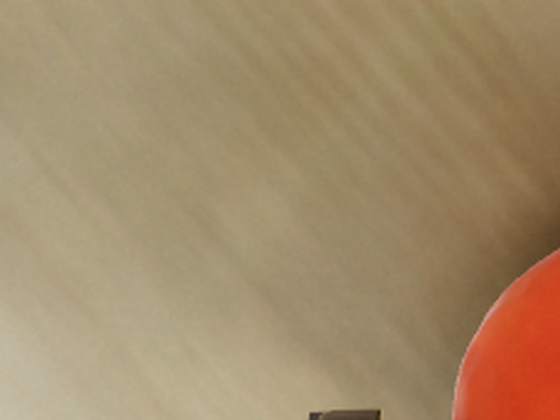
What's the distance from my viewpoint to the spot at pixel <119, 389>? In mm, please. 200
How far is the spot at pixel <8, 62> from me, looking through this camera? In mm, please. 181
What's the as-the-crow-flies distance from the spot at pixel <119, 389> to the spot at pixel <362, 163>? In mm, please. 44
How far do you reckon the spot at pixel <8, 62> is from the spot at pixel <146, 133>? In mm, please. 17
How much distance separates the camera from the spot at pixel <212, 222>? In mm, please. 188
